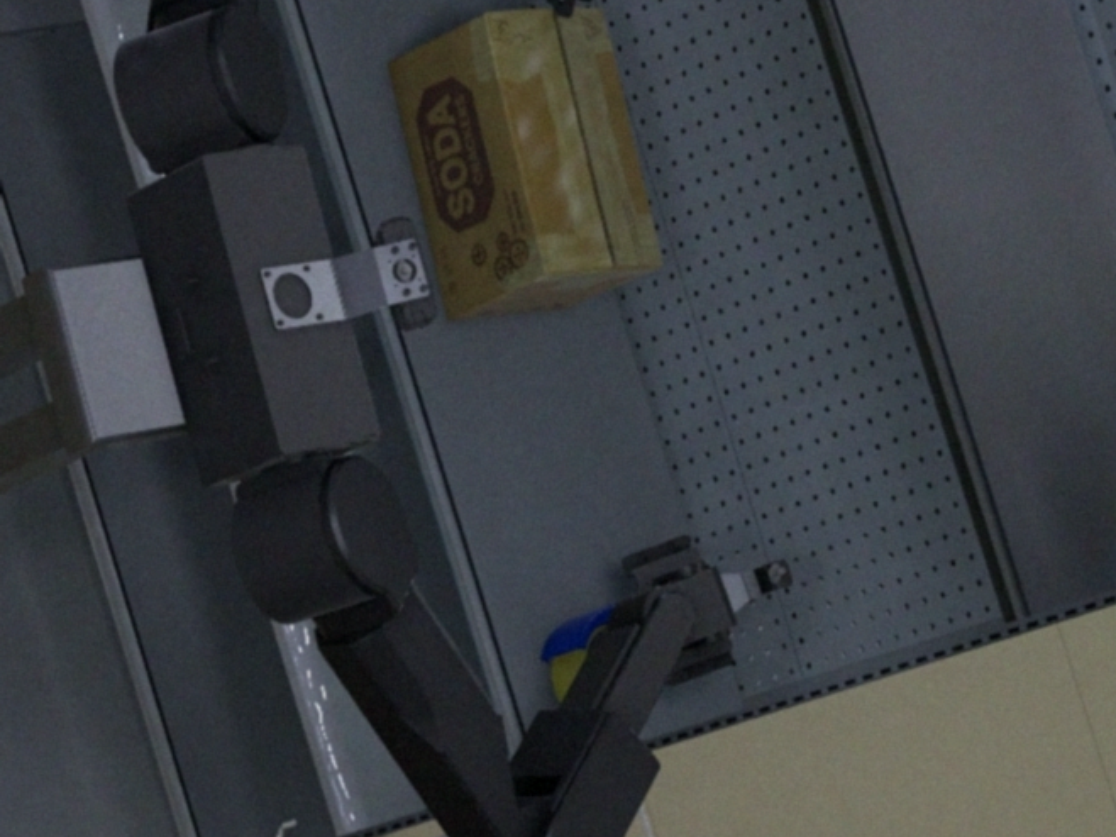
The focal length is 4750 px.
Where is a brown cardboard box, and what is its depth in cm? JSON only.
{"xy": [510, 78], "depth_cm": 442.2}
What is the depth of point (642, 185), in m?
4.496
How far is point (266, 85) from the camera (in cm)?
404.2
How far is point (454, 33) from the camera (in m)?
4.461
